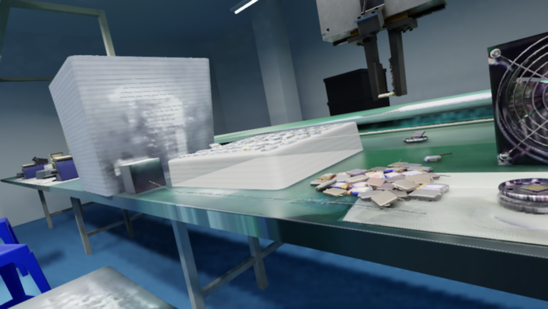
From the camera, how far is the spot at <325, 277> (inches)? 57.4
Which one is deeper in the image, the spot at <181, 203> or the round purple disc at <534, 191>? spot at <181, 203>
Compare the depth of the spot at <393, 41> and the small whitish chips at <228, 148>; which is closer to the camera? spot at <393, 41>
